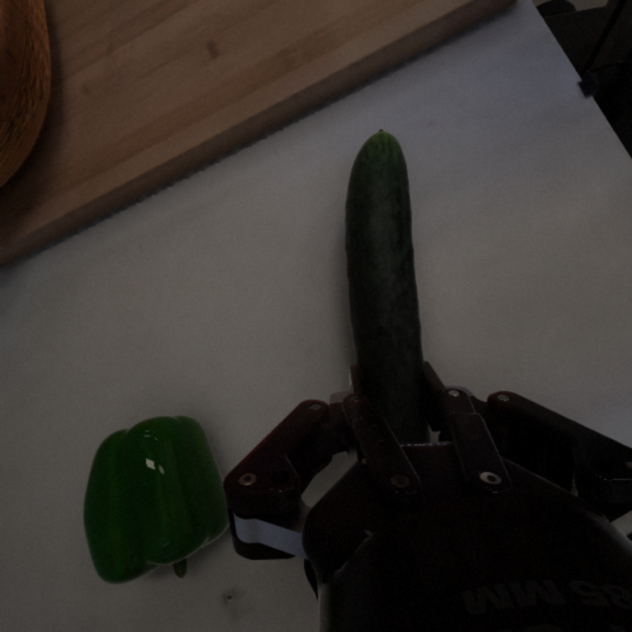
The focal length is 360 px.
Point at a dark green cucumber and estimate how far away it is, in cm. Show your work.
Pixel: (392, 397)
Endpoints: (347, 290), (416, 285)
Span in pixels = √((416 − 347)² + (290 − 285)²) = 69 px
True span ≈ 3.8 cm
Depth = focal length × true span ÷ span in pixels = 360 × 3.8 ÷ 69 = 19.8 cm
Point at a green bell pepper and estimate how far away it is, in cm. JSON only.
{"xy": [149, 474], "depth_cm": 19.6}
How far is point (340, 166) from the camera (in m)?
0.275
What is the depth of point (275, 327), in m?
0.263
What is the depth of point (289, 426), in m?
0.142
